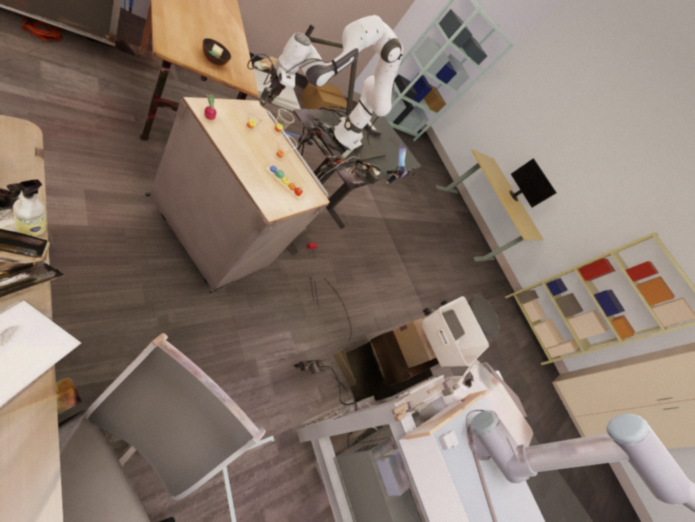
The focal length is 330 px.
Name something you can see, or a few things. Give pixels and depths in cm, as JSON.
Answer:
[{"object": "clear cup", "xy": [258, 110], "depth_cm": 165.7}, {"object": "spray bottle", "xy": [32, 212], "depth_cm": 96.5}, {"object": "dark brown bowl", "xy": [227, 55], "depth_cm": 205.8}]

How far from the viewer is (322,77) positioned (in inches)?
55.17

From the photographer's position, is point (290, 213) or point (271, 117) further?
point (271, 117)

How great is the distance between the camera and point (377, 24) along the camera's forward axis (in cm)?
142.6

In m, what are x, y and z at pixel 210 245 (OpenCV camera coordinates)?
(-0.754, -0.084, 1.795)

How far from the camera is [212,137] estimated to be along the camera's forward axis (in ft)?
4.898

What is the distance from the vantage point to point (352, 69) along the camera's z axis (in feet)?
6.940

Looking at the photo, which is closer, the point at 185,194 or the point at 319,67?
the point at 319,67

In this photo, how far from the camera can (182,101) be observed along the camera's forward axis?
1509 millimetres

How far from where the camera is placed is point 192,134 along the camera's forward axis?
5.095 feet

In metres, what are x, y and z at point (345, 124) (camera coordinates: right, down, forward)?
(-0.010, -0.819, 1.970)

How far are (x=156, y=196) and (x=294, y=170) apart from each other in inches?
34.83

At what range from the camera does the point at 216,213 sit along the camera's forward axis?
1658 millimetres

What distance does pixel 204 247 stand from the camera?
1834 mm

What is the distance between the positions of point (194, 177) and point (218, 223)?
0.257m

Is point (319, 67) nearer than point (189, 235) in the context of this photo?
Yes

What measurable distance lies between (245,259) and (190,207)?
0.414 metres

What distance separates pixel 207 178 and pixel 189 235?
444 mm
